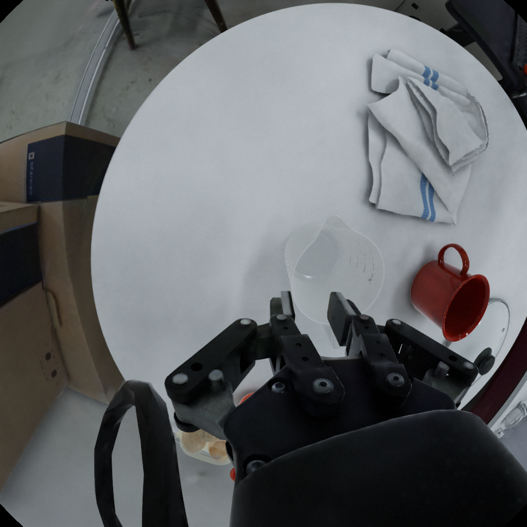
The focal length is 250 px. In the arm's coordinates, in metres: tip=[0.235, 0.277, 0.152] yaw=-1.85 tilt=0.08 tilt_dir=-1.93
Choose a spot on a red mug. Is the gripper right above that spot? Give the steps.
Red mug: at (459, 292)
Spot straight below the gripper: (286, 261)
Error right in the image ≈ 0.255 m
Error up in the image ≈ -0.031 m
Image right, in the arm's axes = (cos(yaw), sin(yaw)) = (cos(-1.85), sin(-1.85)) = (-0.276, -0.961)
Image up, in the arm's axes = (-sin(yaw), cos(yaw)) = (0.961, -0.276)
Move = error right · image right + error up · image up = 0.255 · (-0.276, -0.961) + (-0.031) · (0.961, -0.276) = (-0.100, -0.236) m
Target = tip + move = (0.235, 0.277) + (-0.100, -0.236) = (0.135, 0.041) m
Distance to move = √((-0.100)² + (-0.236)²) = 0.256 m
Lined up (within 0.02 m)? 0.256 ≥ 0.02, so no
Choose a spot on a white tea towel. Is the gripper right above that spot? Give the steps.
White tea towel: at (423, 154)
Spot straight below the gripper: (286, 261)
Error right in the image ≈ 0.150 m
Error up in the image ≈ 0.139 m
Image right, in the arm's axes = (cos(yaw), sin(yaw)) = (cos(-1.85), sin(-1.85)) = (-0.276, -0.961)
Image up, in the arm's axes = (-sin(yaw), cos(yaw)) = (0.961, -0.276)
Move = error right · image right + error up · image up = 0.150 · (-0.276, -0.961) + 0.139 · (0.961, -0.276) = (0.092, -0.183) m
Target = tip + move = (0.235, 0.277) + (0.092, -0.183) = (0.327, 0.094) m
Distance to move = √(0.092² + (-0.183)²) = 0.205 m
Lined up (within 0.02 m)? 0.205 ≥ 0.02, so no
